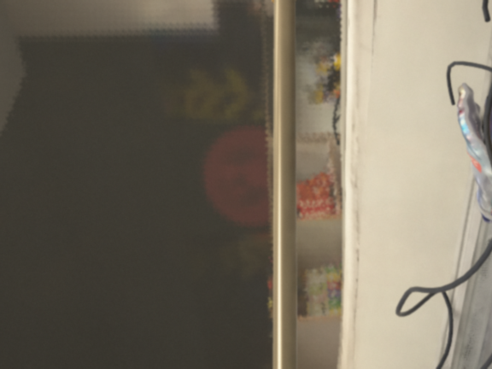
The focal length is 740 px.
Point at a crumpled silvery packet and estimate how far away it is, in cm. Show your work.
Location: (479, 155)
Endpoints: (463, 82), (490, 223)
Size in the image = √((490 - 463)² + (223 - 82)²) = 144 px
Real size ≈ 11.1 cm
Distance from the camera = focal length × real size / size in the image = 740 × 11.1 / 144 = 57.0 cm
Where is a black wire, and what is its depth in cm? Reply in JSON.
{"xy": [491, 94], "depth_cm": 50.6}
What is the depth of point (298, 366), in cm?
107.8
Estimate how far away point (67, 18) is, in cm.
69.0
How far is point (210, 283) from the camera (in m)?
0.94
